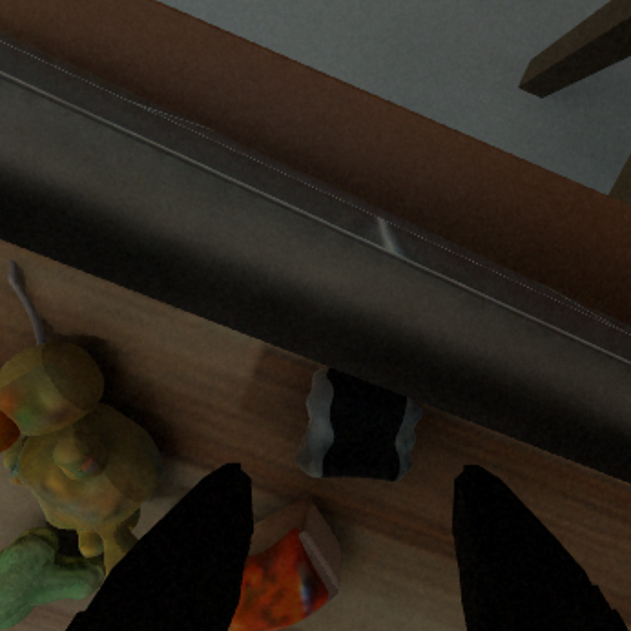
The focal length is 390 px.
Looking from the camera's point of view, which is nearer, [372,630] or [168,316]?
[168,316]

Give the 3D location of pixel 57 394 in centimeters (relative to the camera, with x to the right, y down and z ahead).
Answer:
(-8.0, 2.3, 13.9)

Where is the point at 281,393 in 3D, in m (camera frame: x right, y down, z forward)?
(-0.011, 0.028, 0.158)

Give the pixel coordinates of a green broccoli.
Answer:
(28, 569)

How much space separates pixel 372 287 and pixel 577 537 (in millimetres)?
186

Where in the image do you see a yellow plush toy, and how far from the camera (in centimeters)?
(48,396), 13.8 centimeters

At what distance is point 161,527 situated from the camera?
0.288 ft

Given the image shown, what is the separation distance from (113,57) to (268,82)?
51mm

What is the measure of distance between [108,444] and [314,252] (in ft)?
0.45

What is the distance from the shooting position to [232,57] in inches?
4.71

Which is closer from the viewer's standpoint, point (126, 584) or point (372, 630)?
point (126, 584)

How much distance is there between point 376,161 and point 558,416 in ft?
0.34

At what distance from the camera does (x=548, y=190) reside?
0.394ft

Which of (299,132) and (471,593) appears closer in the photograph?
(471,593)

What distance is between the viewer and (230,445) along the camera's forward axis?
16.9 cm

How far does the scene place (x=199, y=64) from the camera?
122 millimetres

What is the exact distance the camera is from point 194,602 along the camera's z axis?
0.08 m

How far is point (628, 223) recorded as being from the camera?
12.0 cm

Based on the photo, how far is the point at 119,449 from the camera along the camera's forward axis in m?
0.15
